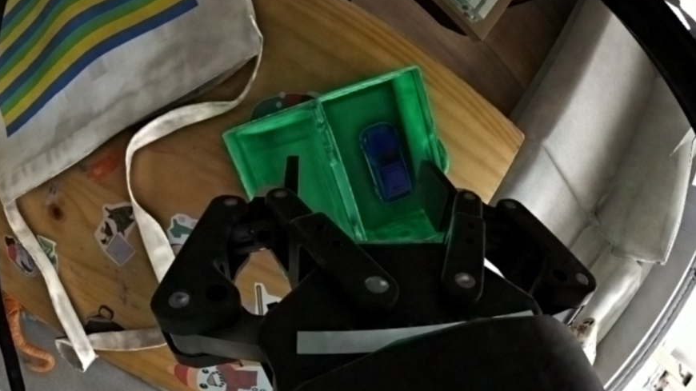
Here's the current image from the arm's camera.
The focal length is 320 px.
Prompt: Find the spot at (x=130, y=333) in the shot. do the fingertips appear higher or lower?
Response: Higher

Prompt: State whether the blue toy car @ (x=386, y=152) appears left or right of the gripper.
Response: Right

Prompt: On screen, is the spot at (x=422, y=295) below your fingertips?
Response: Yes

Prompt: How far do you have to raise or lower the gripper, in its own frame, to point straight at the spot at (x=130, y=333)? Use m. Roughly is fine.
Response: 0.23 meters down

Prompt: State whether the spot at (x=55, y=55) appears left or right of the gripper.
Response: Left

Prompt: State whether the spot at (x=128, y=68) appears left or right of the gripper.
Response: Left

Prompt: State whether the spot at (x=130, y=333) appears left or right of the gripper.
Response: Left

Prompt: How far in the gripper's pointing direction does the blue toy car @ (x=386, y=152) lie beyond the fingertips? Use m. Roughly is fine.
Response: Approximately 0.08 meters

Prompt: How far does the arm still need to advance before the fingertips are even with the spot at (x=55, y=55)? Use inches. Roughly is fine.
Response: Approximately 4 inches

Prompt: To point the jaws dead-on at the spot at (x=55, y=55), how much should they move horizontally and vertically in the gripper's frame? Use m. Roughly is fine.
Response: 0.26 meters left; 0.07 meters up

